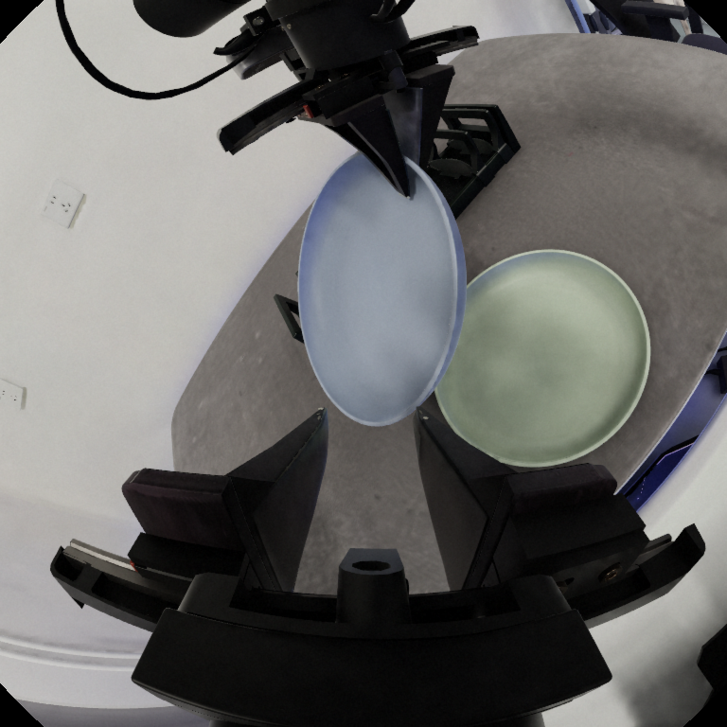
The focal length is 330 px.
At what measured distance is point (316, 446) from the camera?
0.108 meters

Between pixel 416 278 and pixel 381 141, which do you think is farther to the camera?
pixel 416 278

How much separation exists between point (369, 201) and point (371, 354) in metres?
0.121

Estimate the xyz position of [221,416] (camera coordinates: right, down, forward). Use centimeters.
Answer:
(-28.6, 10.7, 62.2)

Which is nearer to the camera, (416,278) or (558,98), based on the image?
(416,278)

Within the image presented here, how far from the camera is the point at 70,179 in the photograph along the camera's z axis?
418 millimetres

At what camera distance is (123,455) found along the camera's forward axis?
0.847 meters

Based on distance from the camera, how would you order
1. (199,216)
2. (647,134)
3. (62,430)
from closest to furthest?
(647,134), (199,216), (62,430)

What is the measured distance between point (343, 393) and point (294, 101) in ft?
0.712

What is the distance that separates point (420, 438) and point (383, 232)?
16.6 cm

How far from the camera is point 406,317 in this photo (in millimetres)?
221

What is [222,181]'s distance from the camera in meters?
0.598

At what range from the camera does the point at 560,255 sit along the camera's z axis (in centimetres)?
25.7

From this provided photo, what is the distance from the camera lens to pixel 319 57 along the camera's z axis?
0.106m

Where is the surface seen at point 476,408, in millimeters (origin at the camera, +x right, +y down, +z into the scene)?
(103, 41, 289)

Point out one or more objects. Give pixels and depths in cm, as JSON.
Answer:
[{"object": "blue plate", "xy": [414, 270], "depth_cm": 20.8}]

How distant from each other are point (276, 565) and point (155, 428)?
99.8 cm

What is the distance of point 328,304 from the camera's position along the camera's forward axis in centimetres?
30.8
